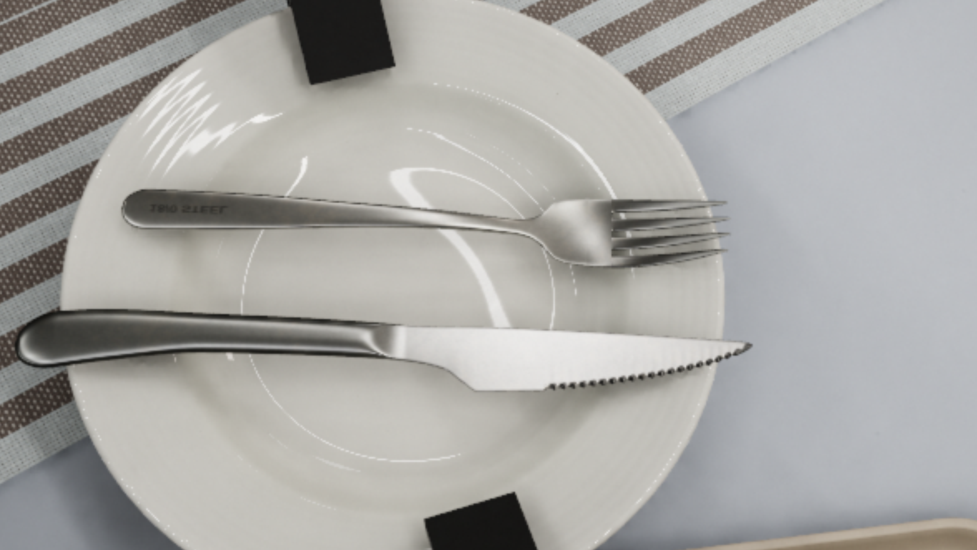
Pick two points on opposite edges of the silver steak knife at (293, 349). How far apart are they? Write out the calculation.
Physical size ≈ 20.6 cm
Edges: (16, 336), (691, 369)
Apparent size = √((691 − 16)² + (369 − 336)²) = 676 px
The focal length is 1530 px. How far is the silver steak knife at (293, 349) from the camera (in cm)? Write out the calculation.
Depth = focal length × physical size / apparent size = 1530 × 20.6 / 676 = 46.6 cm
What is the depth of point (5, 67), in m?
0.570
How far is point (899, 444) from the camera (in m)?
0.569
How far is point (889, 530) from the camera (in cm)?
53.8
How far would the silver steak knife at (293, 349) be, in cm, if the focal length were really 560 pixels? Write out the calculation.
Depth = focal length × physical size / apparent size = 560 × 20.6 / 676 = 17.1 cm
